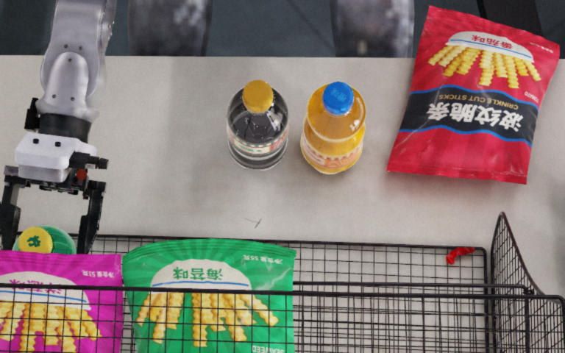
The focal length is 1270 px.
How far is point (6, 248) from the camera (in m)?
1.19
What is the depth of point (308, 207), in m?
1.31
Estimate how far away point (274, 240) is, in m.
1.30
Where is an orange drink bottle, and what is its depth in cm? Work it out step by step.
Location: (346, 130)
Edge pixels: (303, 124), (364, 133)
Span in the image = √((364 - 303)² + (133 - 124)²) = 62 px
Real span ≈ 6.1 cm
Depth = focal length · real span / span in the image = 1270 · 6.1 / 62 = 125.0 cm
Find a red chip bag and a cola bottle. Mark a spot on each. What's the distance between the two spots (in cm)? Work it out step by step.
Red chip bag: at (509, 79), depth ≈ 131.3 cm
Cola bottle: at (258, 140), depth ≈ 122.3 cm
Gap in the image plane ≈ 26.6 cm
Depth gap = 131.3 - 122.3 = 9.0 cm
Straight-line distance = √(gap in the image plane² + depth gap²) = √(26.6² + 9.0²) = 28.1 cm
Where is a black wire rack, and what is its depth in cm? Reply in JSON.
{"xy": [562, 305], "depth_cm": 93.4}
